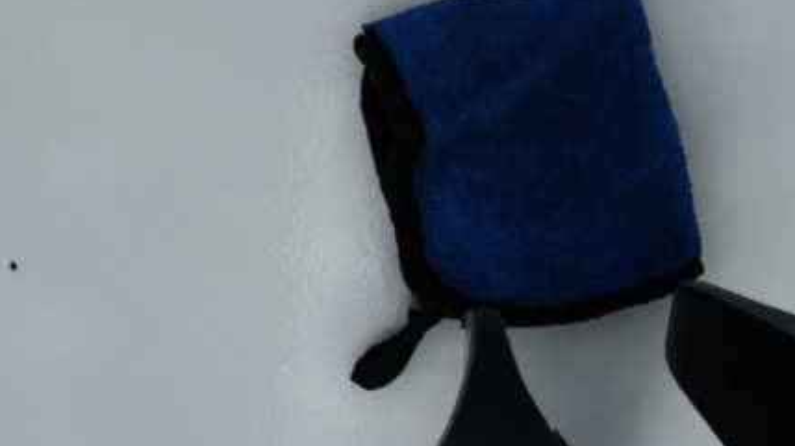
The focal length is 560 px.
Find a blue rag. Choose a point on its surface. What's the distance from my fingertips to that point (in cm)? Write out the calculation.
Where the fingertips would meet: at (588, 330), depth ~ 11.7 cm
Blue rag: at (473, 136), depth ~ 17.3 cm
Ahead = object depth - fingertip depth = 17.3 - 11.7 = 5.6 cm
Right of the fingertips ~ -1.8 cm
Down from the fingertips ~ -4.7 cm
Straight-line distance = sqrt(ahead**2 + right**2 + down**2) = sqrt(5.6**2 + (-1.8)**2 + (-4.7)**2) = 7.5 cm
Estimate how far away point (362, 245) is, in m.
0.19
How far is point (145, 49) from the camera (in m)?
0.18
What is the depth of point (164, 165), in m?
0.19
